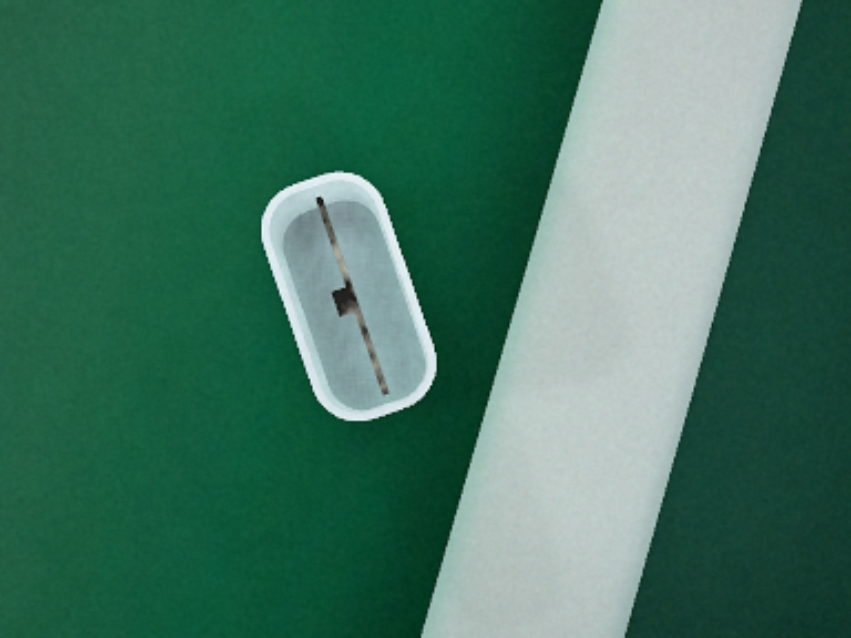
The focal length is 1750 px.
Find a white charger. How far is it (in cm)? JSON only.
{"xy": [320, 224], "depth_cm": 37.0}
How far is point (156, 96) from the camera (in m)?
0.374
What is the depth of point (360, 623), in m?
0.372
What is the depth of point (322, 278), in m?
0.369
